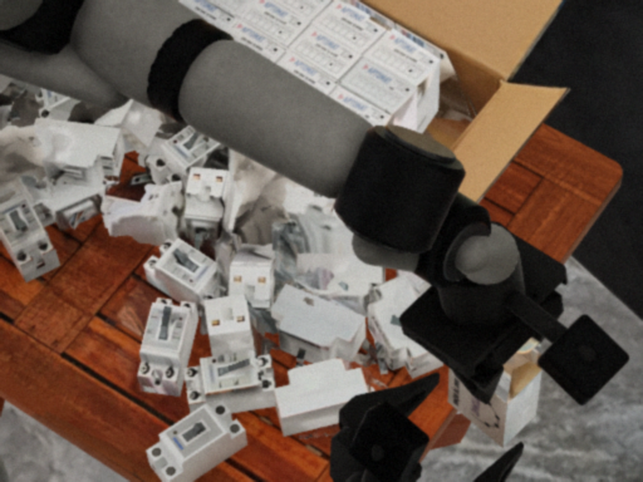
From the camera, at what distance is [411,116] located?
5.134ft

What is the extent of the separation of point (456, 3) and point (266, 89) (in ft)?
1.525

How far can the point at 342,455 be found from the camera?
1314 mm

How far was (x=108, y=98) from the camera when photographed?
47.20 inches

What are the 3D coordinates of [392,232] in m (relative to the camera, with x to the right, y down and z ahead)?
(0.041, -0.005, 1.096)

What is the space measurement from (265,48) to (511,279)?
1.428 ft

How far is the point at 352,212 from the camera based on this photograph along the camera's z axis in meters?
1.103

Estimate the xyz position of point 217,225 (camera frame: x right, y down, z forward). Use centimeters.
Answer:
(-8.3, -1.3, 151.6)

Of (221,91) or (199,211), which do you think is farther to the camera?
(199,211)

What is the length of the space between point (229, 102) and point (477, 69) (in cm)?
44.9

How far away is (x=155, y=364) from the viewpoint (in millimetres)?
1480

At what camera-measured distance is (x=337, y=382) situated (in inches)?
57.49

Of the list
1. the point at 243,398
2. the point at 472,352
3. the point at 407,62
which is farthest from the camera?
the point at 407,62

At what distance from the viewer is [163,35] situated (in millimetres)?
1163

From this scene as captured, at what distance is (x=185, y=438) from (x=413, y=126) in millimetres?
342

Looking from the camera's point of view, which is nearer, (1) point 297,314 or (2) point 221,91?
(2) point 221,91

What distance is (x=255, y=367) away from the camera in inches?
57.47
